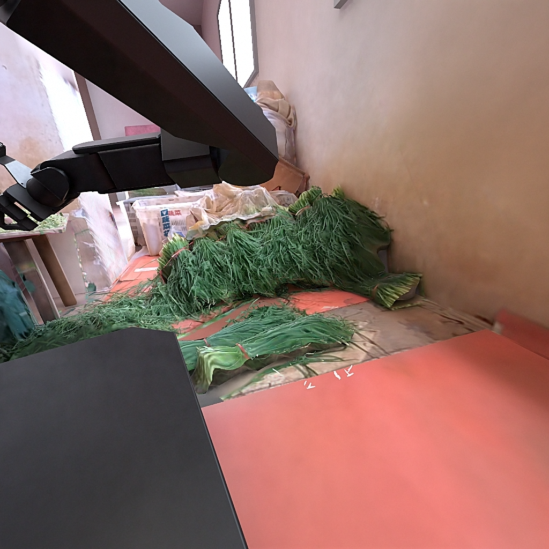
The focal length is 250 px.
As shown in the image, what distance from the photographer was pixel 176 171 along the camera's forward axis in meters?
0.405

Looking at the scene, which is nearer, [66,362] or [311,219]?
[66,362]

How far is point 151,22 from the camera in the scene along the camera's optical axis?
221mm

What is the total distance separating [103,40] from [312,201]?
1.117 metres

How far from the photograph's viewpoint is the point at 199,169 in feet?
1.331

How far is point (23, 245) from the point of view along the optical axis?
0.788 metres

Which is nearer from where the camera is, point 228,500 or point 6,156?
point 228,500

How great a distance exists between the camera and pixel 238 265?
1.018 meters

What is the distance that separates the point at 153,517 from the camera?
0.184 meters

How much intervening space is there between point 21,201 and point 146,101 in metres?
0.354

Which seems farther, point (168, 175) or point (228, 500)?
point (168, 175)

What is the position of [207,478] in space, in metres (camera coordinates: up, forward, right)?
(-0.167, 0.206, -0.055)

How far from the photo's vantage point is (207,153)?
1.279ft

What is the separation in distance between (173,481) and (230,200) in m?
1.289

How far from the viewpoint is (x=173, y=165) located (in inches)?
15.79

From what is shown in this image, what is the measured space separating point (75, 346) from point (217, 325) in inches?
19.57

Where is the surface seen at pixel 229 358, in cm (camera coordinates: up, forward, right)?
(-20.8, 62.6, -11.3)
